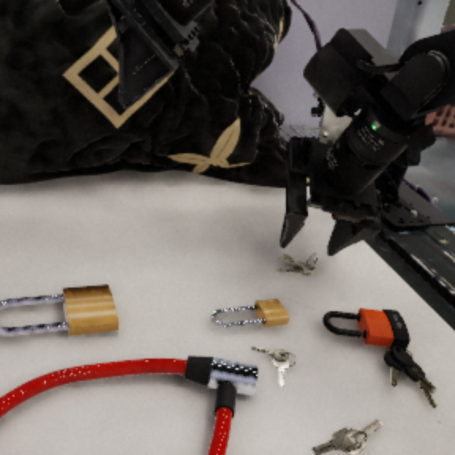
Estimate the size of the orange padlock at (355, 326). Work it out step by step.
Physical size ~ 8.4 cm
Opposite edges: (323, 325), (407, 330)
Size in the image = sqrt((407 - 323)**2 + (330 - 325)**2) = 84 px
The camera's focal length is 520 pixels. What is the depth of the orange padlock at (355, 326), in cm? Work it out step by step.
Distance = focal length * physical size / size in the image = 520 * 8.4 / 84 = 52.0 cm
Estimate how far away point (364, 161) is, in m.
0.509
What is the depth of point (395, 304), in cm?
59.8
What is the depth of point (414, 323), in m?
0.573
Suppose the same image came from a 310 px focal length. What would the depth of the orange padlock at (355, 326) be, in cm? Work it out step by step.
Distance = focal length * physical size / size in the image = 310 * 8.4 / 84 = 31.0 cm
